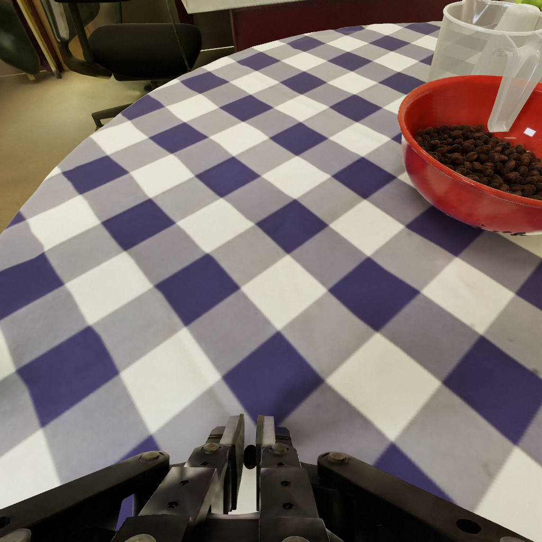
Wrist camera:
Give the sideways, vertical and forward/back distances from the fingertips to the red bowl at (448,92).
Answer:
Right by 15.8 cm, up by 24.0 cm, forward by 9.4 cm.
